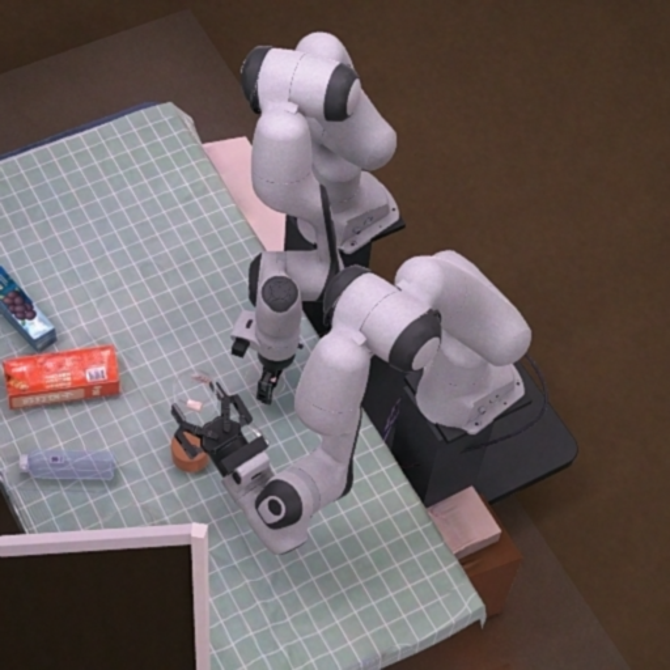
point 374,391 further than 2 metres from cam
yes
Give the 3D distance separating the orange box at pixel 76,372 and the translucent blue bottle at pixel 47,469. (Unit: m)
0.21 metres
Determine whether the blue box at pixel 21,308 is positioned at a distance of less than 1.5 metres from the camera.
no
What's the straight distance from point 186,503 over to the blue box at pixel 21,308, in m?
0.54 metres
Taking depth into account, what's the distance between point 441,579 and point 317,55, in m?
1.01 metres
Where along the depth axis is the orange box at pixel 76,372, counting from the camera, in m?
3.04 metres
Tell me how far into the scene the translucent blue bottle at pixel 47,469 sits, measured from the camera. (Unit: m)
2.93 metres
How far is point 296,263 to point 374,391, in m?
0.92 metres
